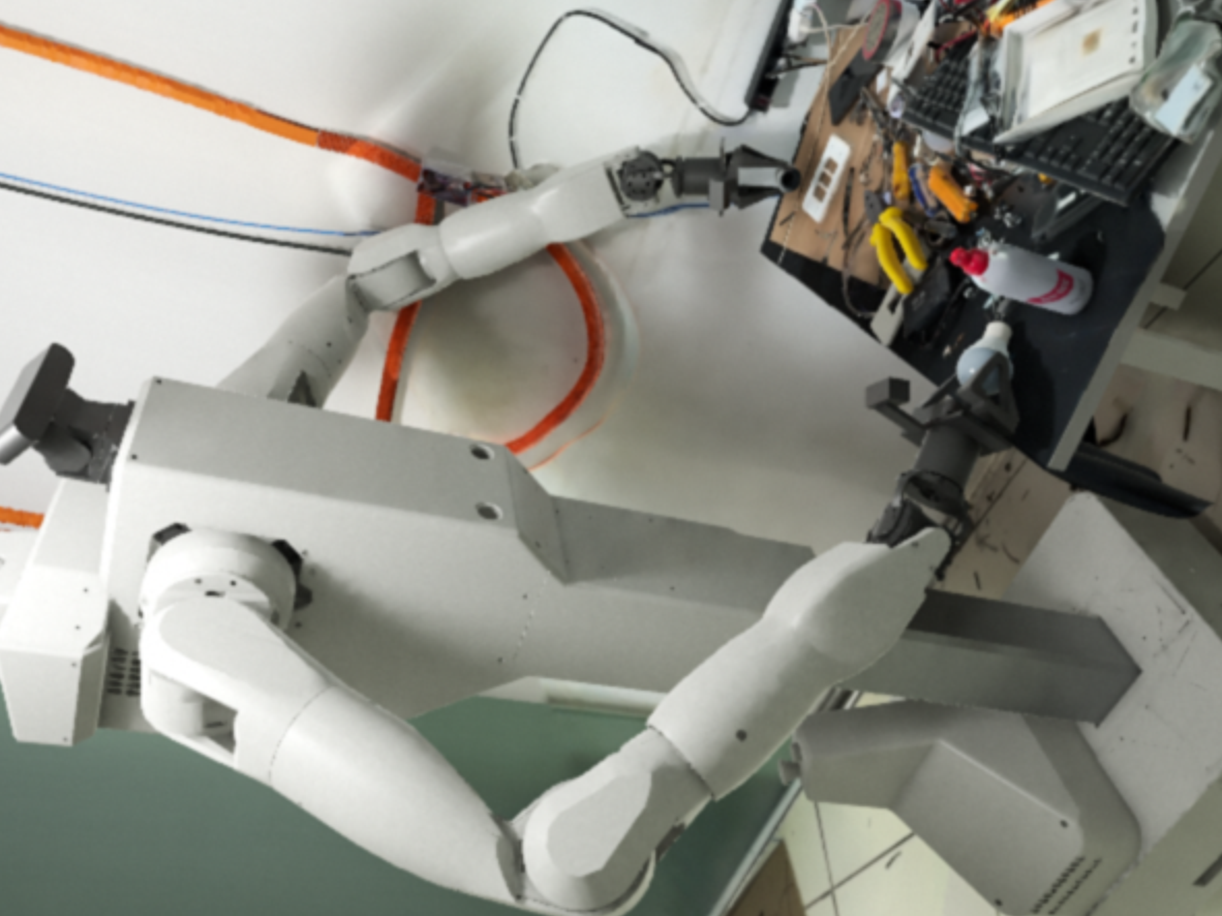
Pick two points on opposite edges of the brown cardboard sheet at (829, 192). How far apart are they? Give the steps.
Real span ≈ 20.3 cm
Endpoints: (802, 254), (859, 126)
Apparent span = √((859 - 802)² + (254 - 126)²) = 140 px
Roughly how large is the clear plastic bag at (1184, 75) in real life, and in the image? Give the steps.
Real span ≈ 10.5 cm
Endpoints: (1155, 127), (1215, 23)
Apparent span = √((1215 - 1155)² + (127 - 23)²) = 120 px
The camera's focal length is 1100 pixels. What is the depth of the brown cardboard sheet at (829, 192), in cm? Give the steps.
Depth = focal length · real span / apparent span = 1100 · 20.3 / 140 = 159.5 cm
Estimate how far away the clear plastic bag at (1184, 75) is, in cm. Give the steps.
Depth = focal length · real span / apparent span = 1100 · 10.5 / 120 = 96.2 cm
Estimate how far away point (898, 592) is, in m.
1.038
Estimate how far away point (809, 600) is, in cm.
102.1
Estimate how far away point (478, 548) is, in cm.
123.0
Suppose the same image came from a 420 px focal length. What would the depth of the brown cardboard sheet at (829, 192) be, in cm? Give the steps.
Depth = focal length · real span / apparent span = 420 · 20.3 / 140 = 60.9 cm
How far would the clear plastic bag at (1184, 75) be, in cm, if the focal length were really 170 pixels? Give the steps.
Depth = focal length · real span / apparent span = 170 · 10.5 / 120 = 14.9 cm
